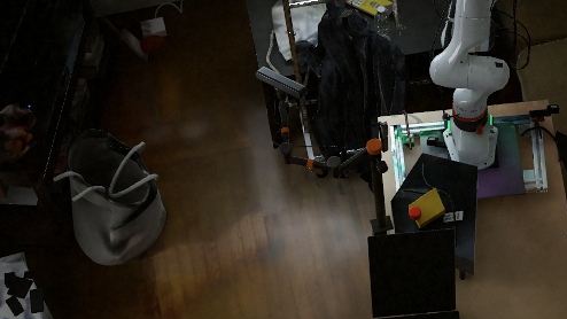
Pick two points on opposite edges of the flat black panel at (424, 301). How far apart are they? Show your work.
Real size ~ 26.4 cm
Edge pixels: (371, 306), (455, 299)
Size in the image = sqrt((455 - 371)**2 + (306 - 299)**2) = 84 px
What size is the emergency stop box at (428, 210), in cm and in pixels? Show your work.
Real size ~ 9.2 cm
Edge pixels: (420, 198), (435, 222)
Size in the image = sqrt((435 - 420)**2 + (222 - 198)**2) = 28 px
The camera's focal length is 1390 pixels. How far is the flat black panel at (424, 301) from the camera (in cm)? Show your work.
Depth = focal length * real size / size in the image = 1390 * 26.4 / 84 = 436.9 cm
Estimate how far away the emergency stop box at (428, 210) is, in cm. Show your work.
Depth = focal length * real size / size in the image = 1390 * 9.2 / 28 = 456.7 cm
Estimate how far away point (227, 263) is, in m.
5.47
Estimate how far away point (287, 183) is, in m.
5.66
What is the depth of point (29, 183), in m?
5.30
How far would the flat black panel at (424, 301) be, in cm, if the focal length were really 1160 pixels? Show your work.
Depth = focal length * real size / size in the image = 1160 * 26.4 / 84 = 364.6 cm
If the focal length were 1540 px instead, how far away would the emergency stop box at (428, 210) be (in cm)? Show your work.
Depth = focal length * real size / size in the image = 1540 * 9.2 / 28 = 506.0 cm
